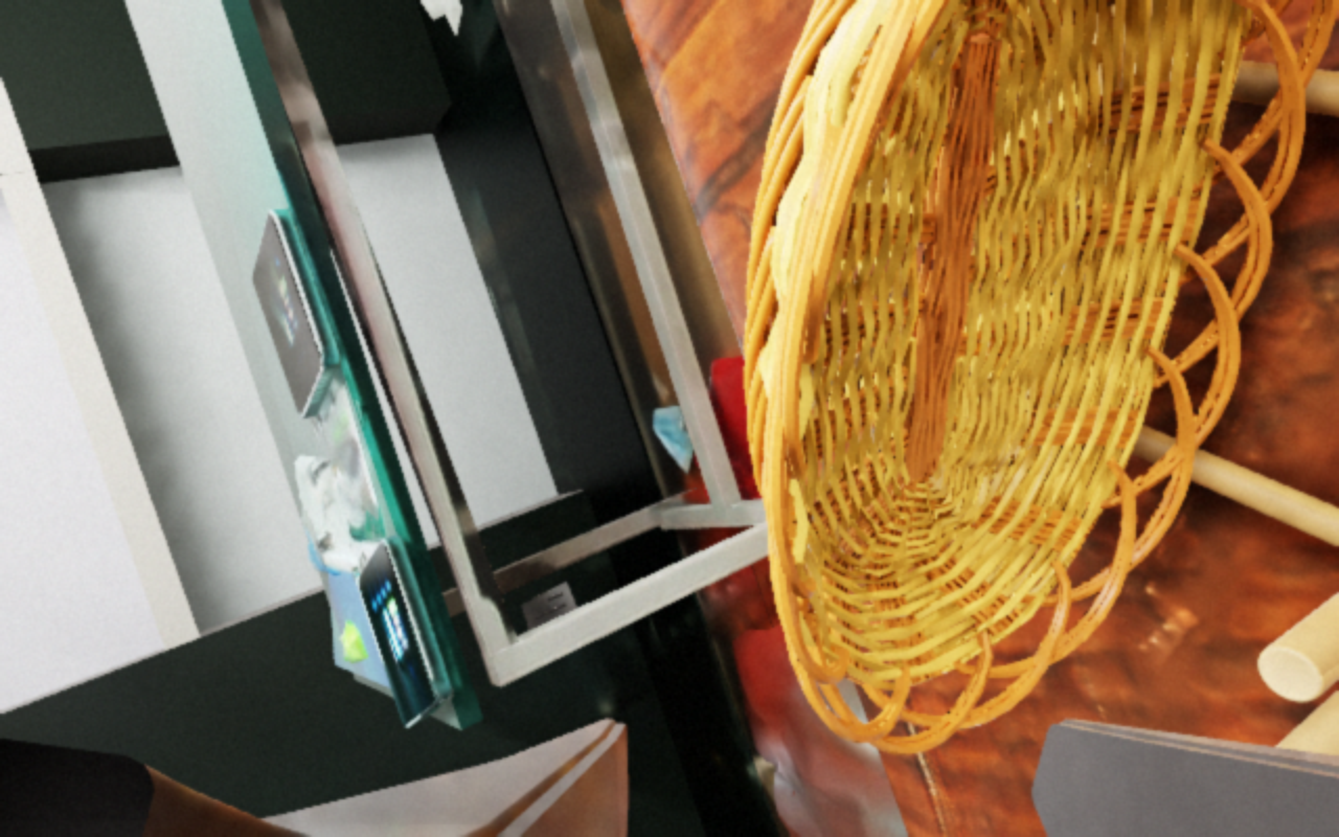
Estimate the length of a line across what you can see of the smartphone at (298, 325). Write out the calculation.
Physical span ≈ 21.0 cm
Edges: (263, 224), (324, 399)
Apparent span = √((324 − 263)² + (399 − 224)²) = 185 px
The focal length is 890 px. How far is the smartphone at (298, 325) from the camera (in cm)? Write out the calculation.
Distance = focal length × physical span ÷ apparent span = 890 × 21.0 ÷ 185 = 101.0 cm
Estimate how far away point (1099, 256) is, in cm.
22.6
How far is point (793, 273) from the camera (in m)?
0.135
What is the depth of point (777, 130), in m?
0.167
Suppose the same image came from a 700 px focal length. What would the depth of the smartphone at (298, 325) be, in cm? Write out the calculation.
Distance = focal length × physical span ÷ apparent span = 700 × 21.0 ÷ 185 = 79.5 cm
